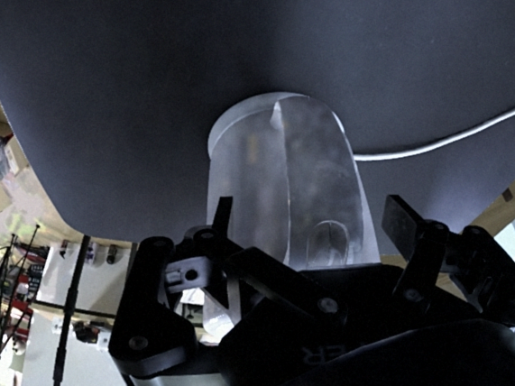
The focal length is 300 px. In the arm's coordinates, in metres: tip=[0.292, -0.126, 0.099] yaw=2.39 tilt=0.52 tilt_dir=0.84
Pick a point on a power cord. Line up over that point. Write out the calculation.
Power cord: pixel (468, 131)
Spot straight below the gripper: (296, 132)
Error right in the picture ≈ 0.210 m
Error up in the picture ≈ -0.033 m
Picture right, in the arm's axes = (cos(yaw), sin(yaw)) = (cos(2.39), sin(2.39)) = (-0.731, 0.683)
Picture up, in the arm's axes = (-sin(yaw), cos(yaw)) = (-0.683, -0.731)
Move = error right × picture right + error up × picture up = 0.210 × (-0.731, 0.683) + (-0.033) × (-0.683, -0.731) = (-0.131, 0.168) m
New position = tip + move = (0.292, -0.126) + (-0.131, 0.168) = (0.161, 0.042) m
Length of the move = √((-0.131)² + 0.168²) = 0.213 m
Lined up before moving (within 0.02 m)? 0.213 ≥ 0.02, so no
